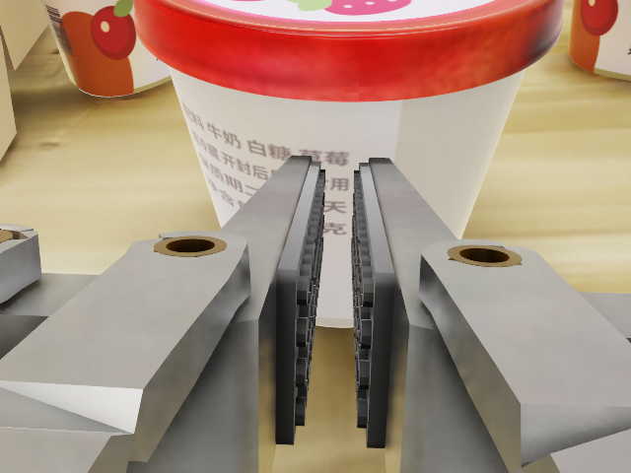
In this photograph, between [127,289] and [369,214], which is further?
[369,214]

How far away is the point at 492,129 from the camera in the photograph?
0.15 metres

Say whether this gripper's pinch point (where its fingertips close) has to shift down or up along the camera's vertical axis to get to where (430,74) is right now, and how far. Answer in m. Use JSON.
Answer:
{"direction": "up", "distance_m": 0.024}

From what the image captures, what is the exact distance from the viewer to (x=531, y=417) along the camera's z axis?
3.0cm

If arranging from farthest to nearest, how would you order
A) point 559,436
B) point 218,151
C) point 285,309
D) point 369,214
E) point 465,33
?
point 218,151
point 465,33
point 369,214
point 285,309
point 559,436

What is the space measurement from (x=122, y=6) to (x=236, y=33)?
0.576 feet

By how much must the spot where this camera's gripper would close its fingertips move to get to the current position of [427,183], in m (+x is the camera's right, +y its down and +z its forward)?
(0.020, -0.006, 0.010)

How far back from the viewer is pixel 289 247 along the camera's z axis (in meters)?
0.07

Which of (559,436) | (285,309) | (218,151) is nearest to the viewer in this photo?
(559,436)

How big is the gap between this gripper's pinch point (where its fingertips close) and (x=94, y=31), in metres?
0.19

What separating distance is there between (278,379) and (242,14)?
0.265ft

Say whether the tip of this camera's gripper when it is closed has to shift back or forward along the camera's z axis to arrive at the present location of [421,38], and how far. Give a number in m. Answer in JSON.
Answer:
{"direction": "back", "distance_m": 0.021}

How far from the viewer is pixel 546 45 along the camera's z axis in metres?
0.13

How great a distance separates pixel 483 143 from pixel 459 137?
0.01m

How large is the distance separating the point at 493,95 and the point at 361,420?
0.09 meters

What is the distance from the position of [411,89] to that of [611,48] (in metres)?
0.22

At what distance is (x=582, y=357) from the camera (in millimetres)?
35

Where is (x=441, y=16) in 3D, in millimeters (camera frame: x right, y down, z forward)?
(24, -42, 121)

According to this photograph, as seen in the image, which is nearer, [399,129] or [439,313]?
[439,313]

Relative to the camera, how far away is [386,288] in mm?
64

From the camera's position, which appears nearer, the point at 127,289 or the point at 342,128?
the point at 127,289

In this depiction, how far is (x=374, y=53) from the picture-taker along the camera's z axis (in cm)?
11.4

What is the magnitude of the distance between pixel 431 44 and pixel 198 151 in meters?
0.07

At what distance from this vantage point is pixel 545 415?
0.098 ft

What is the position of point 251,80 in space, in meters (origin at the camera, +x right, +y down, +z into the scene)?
(-0.012, -0.029, 0.121)

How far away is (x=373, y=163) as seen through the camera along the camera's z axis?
5.00 inches

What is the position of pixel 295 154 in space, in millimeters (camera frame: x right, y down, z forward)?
(-4, -17, 136)
